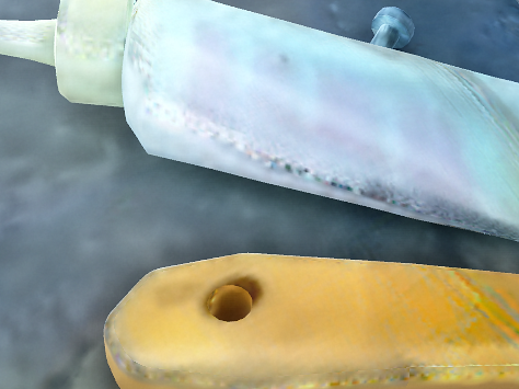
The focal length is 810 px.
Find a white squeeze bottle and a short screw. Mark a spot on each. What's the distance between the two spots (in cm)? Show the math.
White squeeze bottle: pixel (327, 125), depth ≈ 15.1 cm
Short screw: pixel (390, 31), depth ≈ 18.8 cm
Gap across the image ≈ 3.0 cm
Depth gap = 18.8 − 15.1 = 3.7 cm
Total distance = √(gap across the image² + depth gap²) = √(3.0² + 3.7²) = 4.8 cm
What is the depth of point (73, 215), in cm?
15.0
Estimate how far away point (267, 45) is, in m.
0.155
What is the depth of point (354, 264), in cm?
13.9
